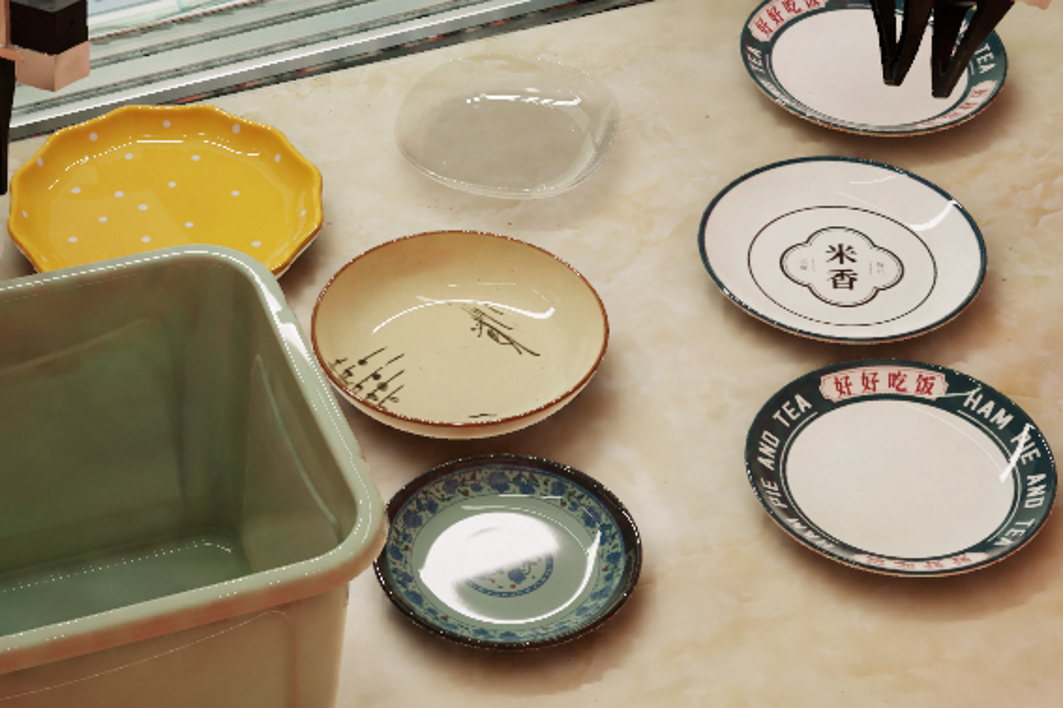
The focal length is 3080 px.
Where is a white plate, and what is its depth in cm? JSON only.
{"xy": [825, 281], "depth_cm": 190.3}
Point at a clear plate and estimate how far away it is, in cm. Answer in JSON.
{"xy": [518, 145], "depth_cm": 199.6}
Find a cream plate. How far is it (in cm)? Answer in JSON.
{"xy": [510, 339], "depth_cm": 185.0}
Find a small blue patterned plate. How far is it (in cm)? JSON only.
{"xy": [527, 532], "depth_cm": 173.4}
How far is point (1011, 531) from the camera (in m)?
1.74
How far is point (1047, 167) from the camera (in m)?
2.01
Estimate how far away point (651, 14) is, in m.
2.12
